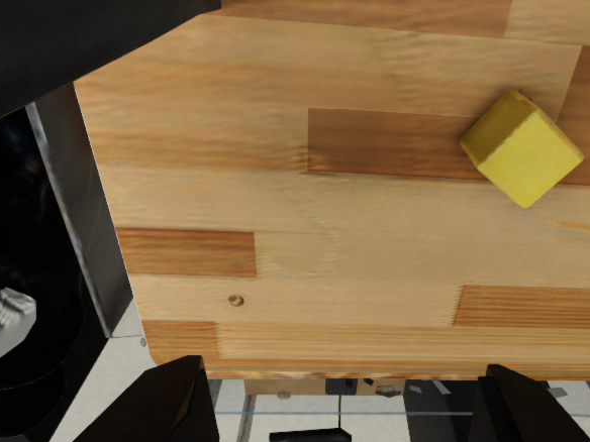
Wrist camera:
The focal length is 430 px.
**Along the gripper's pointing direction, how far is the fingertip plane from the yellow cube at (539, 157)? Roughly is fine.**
9 centimetres

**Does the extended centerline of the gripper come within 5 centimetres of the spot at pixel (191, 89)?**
no

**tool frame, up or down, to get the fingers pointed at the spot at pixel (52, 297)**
down

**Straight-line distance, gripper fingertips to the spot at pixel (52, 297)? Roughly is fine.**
37 centimetres

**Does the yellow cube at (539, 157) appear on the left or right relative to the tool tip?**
right

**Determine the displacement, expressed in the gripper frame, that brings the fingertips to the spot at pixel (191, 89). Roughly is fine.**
6 centimetres to the left, then 5 centimetres up, then 11 centimetres forward

